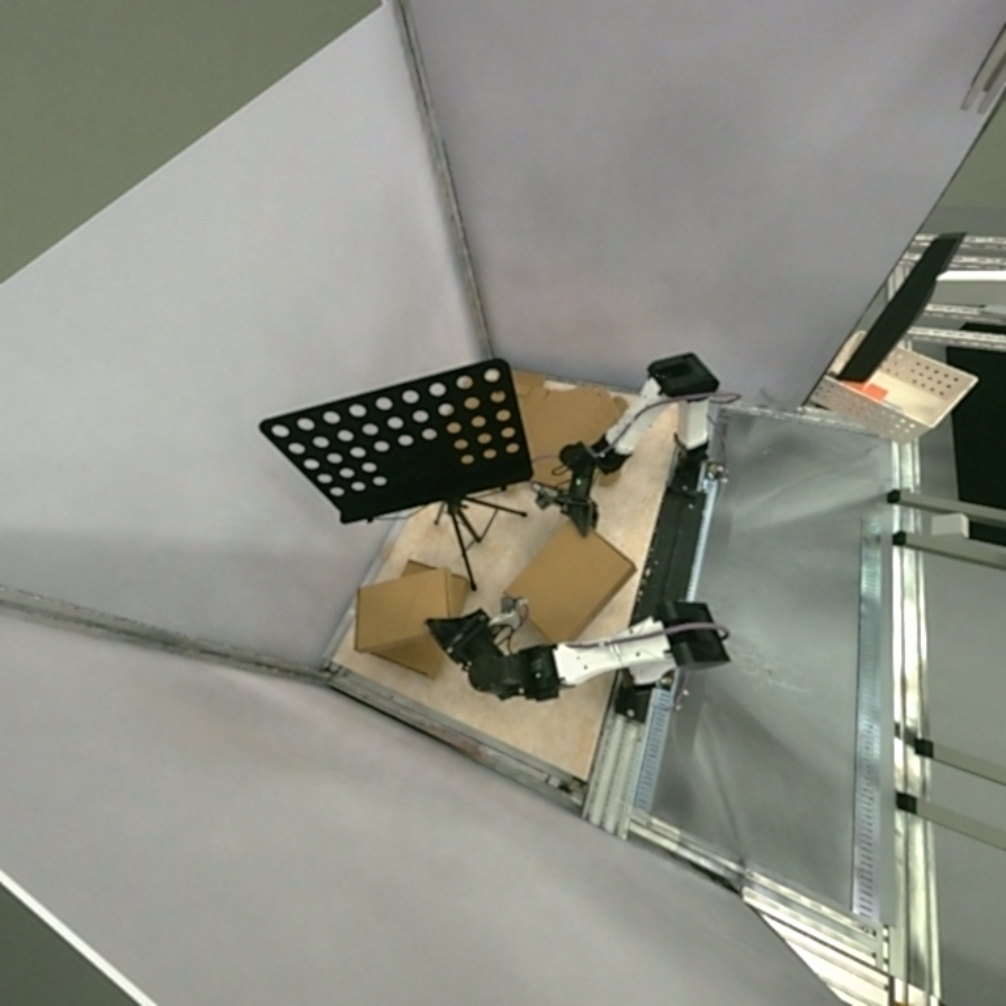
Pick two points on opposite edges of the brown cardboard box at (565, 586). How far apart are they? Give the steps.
True size ≈ 26.9 cm
Edges: (530, 626), (607, 539)
Size in pixels = √((607 − 530)² + (626 − 539)²) = 116 px
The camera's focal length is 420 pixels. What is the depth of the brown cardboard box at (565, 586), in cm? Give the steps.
Depth = focal length × true size ÷ size in pixels = 420 × 26.9 ÷ 116 = 97.4 cm
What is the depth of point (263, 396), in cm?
78.7
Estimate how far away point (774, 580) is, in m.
1.05
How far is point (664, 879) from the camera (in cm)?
68.3
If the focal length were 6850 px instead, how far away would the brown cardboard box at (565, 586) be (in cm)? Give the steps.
Depth = focal length × true size ÷ size in pixels = 6850 × 26.9 ÷ 116 = 1588.5 cm
